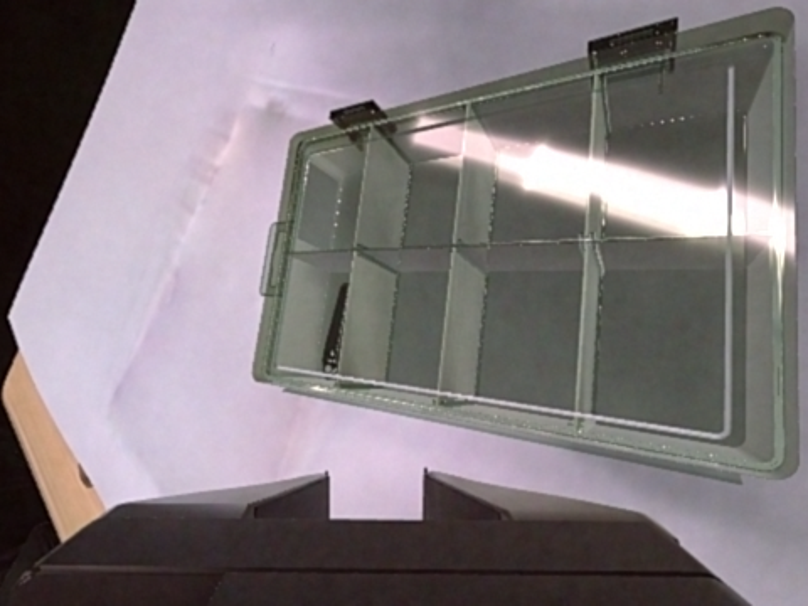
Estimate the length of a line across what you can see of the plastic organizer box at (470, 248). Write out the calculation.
Real size: about 19.5 cm
Edge pixels: (266, 250), (796, 245)
Size in pixels = sqrt((796 - 266)^2 + (250 - 245)^2) = 530 px
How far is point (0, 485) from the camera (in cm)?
126.7
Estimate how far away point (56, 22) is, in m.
0.97
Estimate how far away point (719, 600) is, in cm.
3.5
